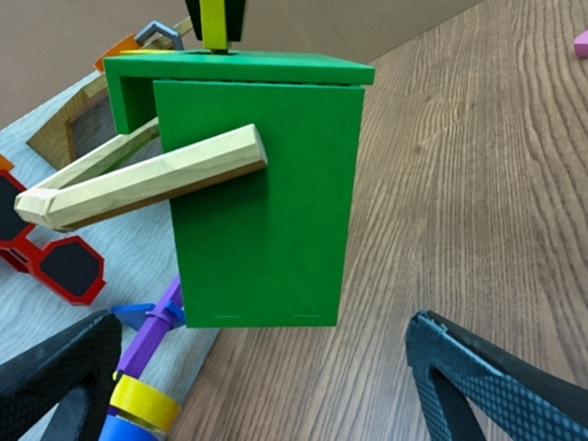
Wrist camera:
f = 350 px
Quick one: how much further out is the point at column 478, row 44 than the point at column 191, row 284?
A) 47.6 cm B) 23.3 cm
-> A
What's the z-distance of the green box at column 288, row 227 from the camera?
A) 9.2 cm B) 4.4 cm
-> A
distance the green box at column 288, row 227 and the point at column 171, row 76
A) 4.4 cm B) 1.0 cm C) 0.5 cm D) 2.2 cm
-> A
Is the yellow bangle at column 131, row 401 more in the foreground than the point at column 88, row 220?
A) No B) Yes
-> A
